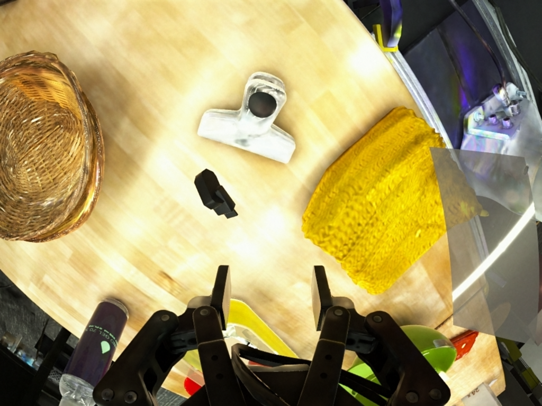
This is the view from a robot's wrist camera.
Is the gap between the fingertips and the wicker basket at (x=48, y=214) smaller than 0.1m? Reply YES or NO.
NO
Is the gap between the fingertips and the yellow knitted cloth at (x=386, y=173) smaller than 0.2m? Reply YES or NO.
YES
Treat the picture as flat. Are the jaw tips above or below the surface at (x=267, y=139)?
below
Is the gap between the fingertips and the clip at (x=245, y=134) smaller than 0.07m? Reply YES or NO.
NO
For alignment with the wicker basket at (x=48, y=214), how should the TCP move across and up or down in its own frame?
0.209m left / 0.025m up
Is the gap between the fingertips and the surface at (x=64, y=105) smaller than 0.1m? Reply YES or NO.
NO
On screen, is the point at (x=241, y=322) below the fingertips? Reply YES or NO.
YES
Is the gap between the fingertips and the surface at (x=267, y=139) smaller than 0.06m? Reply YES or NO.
NO
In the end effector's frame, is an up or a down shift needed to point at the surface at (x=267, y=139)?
up
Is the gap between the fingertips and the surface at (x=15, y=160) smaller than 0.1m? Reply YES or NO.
NO
